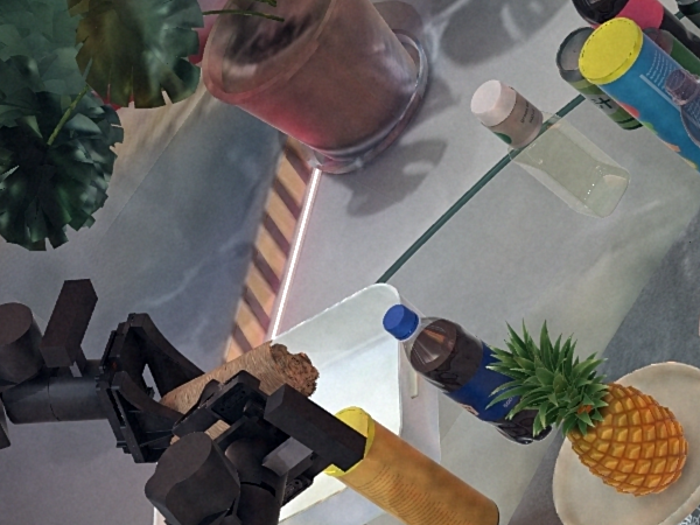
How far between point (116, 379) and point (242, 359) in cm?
11.5

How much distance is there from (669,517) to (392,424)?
1.495 ft

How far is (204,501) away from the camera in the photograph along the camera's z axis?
227.8 cm

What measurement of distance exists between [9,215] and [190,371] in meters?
0.984

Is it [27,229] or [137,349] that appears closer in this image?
[137,349]

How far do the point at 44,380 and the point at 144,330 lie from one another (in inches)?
4.11

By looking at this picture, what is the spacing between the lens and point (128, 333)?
2530mm

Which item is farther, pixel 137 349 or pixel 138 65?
pixel 138 65

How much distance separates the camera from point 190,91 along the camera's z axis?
3.312m

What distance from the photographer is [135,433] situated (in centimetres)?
251.5

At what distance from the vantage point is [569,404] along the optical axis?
8.150 ft

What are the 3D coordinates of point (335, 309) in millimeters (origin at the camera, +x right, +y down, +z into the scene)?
(-16, 51, 2953)

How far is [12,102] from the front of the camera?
11.528 ft

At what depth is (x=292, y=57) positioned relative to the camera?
378.2 cm

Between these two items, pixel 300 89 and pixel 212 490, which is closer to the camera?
pixel 212 490

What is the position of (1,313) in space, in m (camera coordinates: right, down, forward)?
(-0.320, 0.047, 2.525)

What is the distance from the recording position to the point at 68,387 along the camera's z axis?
2.534 m
